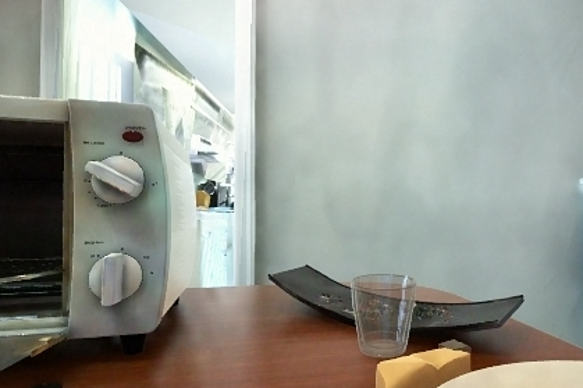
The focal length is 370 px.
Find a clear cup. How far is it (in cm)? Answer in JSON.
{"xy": [381, 330], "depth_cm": 29.2}
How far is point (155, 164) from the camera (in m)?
0.295
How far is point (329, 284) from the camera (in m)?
0.517
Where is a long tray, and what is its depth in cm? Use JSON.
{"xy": [443, 314], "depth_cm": 37.3}
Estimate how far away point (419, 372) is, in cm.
22.3
